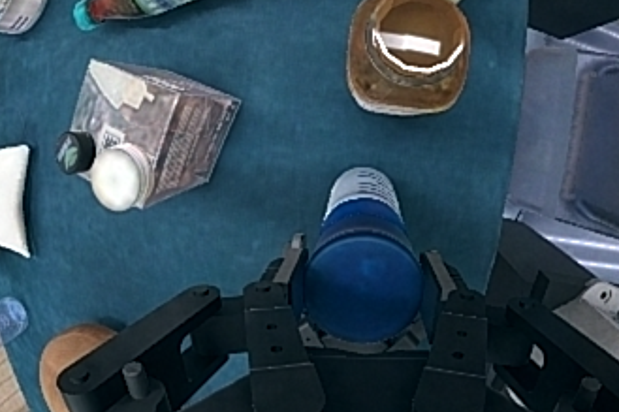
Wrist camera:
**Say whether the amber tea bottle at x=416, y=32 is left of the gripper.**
no

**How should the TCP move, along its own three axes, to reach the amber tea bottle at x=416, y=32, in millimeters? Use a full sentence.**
The fingertips will meet the amber tea bottle at x=416, y=32 after a gripper-frame move of 22 mm to the right, 100 mm up and 17 mm forward.

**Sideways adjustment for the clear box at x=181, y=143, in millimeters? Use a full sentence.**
Compared with the fingertips, the clear box at x=181, y=143 sits off to the side by 125 mm to the left.

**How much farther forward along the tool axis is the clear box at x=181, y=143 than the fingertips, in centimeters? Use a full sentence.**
Looking down the gripper's axis, the fingertips are behind the clear box at x=181, y=143 by 10 cm.

